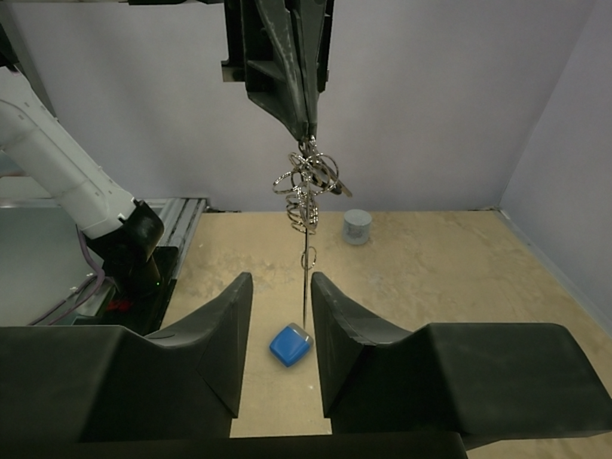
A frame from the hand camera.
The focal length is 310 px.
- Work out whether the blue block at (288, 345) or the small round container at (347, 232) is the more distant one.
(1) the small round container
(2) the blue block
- 1
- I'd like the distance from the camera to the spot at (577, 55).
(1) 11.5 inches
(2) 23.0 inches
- 2
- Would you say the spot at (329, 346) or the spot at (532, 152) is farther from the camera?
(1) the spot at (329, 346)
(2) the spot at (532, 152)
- 2
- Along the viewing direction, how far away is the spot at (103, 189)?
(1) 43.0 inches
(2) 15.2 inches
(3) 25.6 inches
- 2
